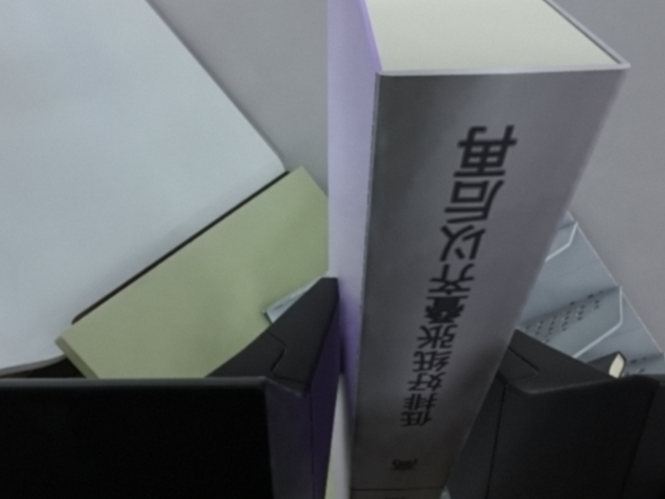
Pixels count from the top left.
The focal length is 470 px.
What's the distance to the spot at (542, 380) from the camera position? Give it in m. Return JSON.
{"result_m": 0.061}
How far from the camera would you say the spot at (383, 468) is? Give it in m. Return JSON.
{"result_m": 0.065}
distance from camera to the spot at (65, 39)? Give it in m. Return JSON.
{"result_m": 0.475}
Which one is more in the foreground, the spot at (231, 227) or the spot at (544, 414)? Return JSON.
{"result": "spot at (544, 414)"}
